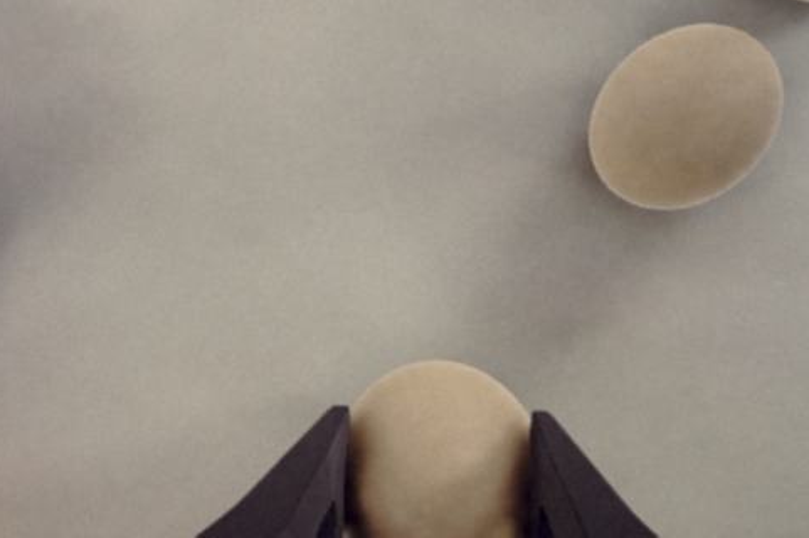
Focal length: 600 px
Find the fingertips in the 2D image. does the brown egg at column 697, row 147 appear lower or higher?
Higher
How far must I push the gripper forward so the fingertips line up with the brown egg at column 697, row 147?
4.4 centimeters
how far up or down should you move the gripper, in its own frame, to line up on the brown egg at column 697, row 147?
Up 3.9 centimeters
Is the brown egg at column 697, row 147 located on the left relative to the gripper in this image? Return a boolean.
False
